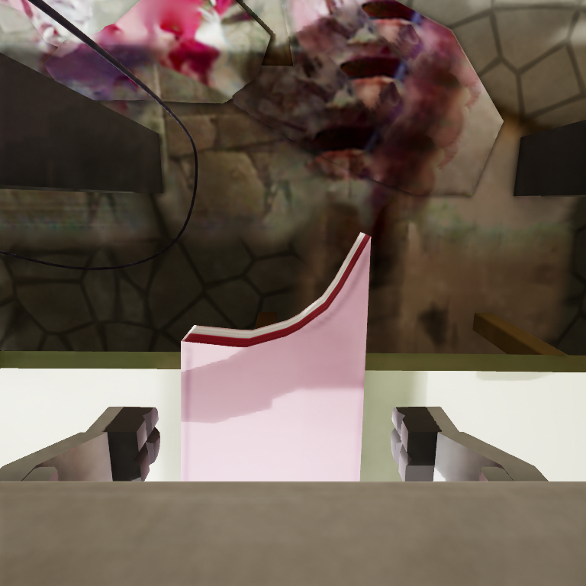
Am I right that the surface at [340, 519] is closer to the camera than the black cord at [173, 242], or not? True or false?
True

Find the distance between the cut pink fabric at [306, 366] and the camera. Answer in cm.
13.4 cm

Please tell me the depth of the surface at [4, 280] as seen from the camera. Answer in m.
1.048 m

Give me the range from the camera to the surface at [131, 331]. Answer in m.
1.083 m

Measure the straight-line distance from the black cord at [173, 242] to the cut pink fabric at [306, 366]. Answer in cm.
95.3 cm

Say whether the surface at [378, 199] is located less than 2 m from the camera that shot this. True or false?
True

